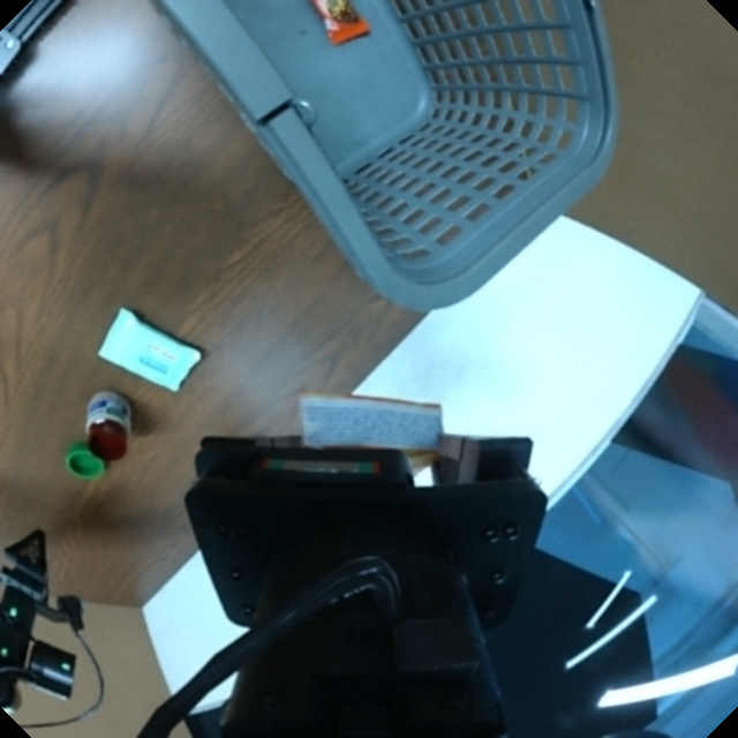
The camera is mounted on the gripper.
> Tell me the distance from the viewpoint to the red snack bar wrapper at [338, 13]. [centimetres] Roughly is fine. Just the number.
23
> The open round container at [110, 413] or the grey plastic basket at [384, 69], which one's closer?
grey plastic basket
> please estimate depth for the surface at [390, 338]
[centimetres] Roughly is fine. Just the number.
63
